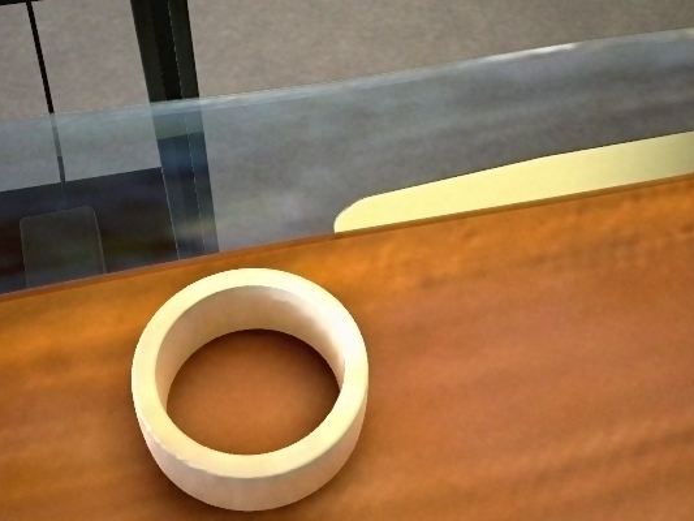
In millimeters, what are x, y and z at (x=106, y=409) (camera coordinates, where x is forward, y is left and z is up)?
(181, 45, -28)

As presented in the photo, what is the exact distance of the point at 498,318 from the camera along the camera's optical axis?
0.20 meters

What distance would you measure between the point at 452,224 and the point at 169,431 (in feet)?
0.26

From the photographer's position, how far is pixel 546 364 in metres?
0.19

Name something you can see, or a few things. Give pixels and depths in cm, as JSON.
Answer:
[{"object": "ring", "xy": [314, 314], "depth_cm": 17.8}]

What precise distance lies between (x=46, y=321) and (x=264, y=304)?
0.146ft

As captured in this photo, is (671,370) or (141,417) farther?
(671,370)

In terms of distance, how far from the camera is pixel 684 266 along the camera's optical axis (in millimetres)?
204

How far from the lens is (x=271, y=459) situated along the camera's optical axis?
15.9 cm

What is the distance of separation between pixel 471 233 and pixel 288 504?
70 millimetres

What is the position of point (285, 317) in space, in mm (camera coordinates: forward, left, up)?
(185, 12, -11)

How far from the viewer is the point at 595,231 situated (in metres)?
0.21

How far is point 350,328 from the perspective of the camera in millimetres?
174

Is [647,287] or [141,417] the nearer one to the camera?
[141,417]

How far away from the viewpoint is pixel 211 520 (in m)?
0.17

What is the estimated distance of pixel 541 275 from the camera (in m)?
0.20
